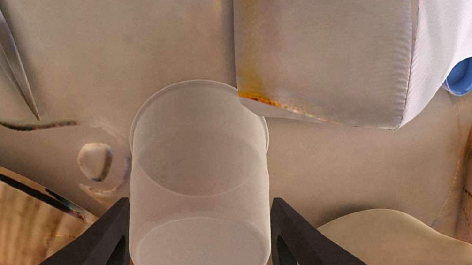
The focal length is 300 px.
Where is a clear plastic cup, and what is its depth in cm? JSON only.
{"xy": [172, 197], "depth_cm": 9.1}
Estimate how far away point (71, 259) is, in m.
0.071
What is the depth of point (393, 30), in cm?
7.9
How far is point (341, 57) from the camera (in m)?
0.096
